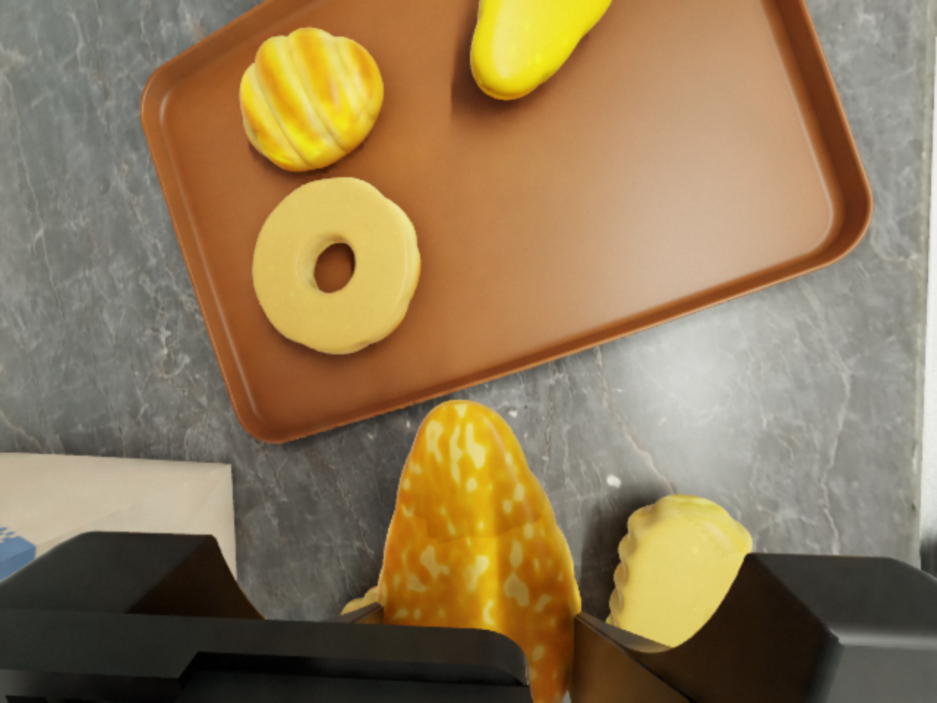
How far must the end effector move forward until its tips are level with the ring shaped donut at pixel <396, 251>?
94 mm

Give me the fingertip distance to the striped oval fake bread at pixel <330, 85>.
262 mm

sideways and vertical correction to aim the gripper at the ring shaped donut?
left 48 mm, up 137 mm

